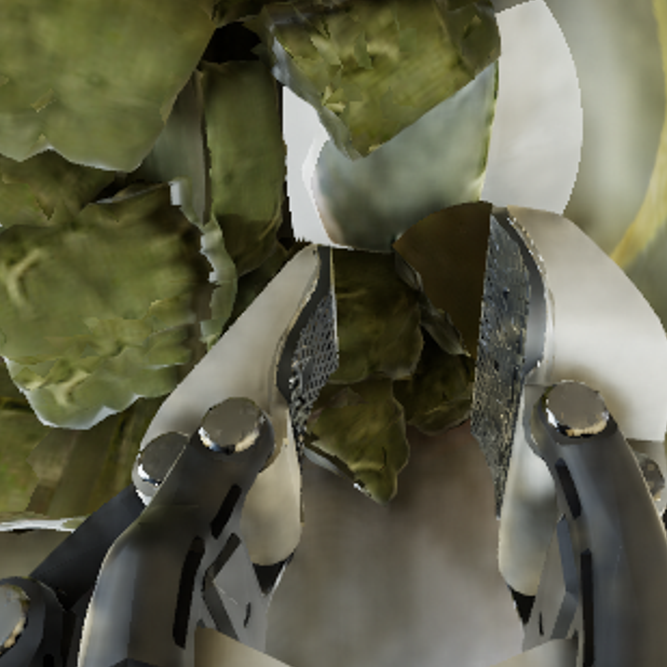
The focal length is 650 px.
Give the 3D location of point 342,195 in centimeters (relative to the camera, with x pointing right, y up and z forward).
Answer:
(0.3, 4.1, 18.4)

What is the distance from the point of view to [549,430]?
7.9 centimetres

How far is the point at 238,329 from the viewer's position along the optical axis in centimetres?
11.0

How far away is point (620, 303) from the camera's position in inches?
3.29

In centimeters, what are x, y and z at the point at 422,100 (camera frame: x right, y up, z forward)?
(1.9, 5.0, 13.1)

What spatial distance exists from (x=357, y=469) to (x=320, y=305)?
0.088 meters

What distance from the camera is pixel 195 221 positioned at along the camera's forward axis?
0.157 metres

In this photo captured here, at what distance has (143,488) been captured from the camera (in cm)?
9.4

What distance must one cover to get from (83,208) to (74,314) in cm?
2.4

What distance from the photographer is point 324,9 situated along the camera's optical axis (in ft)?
0.413

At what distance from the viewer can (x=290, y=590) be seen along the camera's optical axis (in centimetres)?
20.4

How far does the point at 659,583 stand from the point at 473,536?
13.4 centimetres

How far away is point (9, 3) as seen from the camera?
0.093m

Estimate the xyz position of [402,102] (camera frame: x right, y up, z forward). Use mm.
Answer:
(15, 50, 132)

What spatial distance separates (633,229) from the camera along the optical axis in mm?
177
